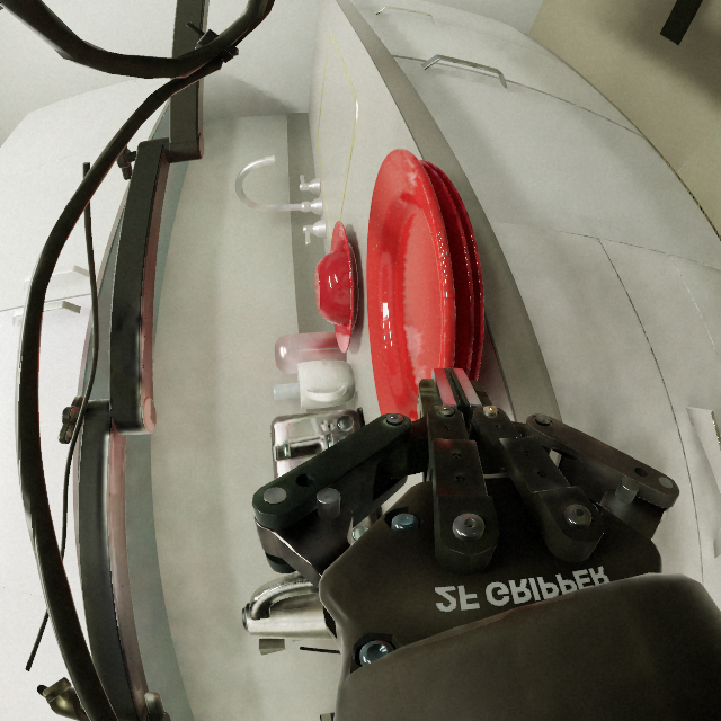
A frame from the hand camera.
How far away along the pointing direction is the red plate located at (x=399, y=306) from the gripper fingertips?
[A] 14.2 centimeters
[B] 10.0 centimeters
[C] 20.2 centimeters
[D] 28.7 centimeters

[C]

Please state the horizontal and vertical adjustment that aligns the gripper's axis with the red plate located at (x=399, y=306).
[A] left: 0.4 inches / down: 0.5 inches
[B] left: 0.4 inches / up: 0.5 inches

[A]

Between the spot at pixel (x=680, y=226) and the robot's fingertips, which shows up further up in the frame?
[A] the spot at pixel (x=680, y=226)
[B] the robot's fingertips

[A]

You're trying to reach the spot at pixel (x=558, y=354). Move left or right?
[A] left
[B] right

[B]

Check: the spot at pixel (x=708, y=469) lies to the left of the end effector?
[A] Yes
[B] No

[B]

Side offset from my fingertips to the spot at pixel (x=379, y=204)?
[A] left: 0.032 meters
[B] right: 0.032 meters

[A]

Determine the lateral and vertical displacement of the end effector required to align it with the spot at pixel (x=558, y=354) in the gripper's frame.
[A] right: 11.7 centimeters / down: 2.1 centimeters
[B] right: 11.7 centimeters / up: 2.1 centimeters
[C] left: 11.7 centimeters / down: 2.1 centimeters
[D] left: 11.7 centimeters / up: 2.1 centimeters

[A]

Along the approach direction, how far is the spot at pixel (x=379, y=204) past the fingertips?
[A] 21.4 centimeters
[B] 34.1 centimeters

[A]

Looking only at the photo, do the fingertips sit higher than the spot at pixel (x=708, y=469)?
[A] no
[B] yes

[B]

